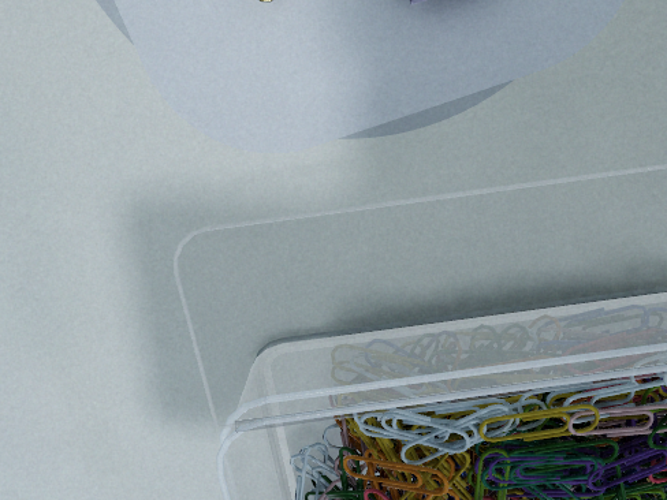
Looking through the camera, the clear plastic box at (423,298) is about 0.149m away.
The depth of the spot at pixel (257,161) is 0.187m.
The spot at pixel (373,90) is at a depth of 0.180m.
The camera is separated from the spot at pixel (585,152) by 0.184m.
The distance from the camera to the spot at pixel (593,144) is 0.183m.
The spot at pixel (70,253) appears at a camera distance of 0.196m.
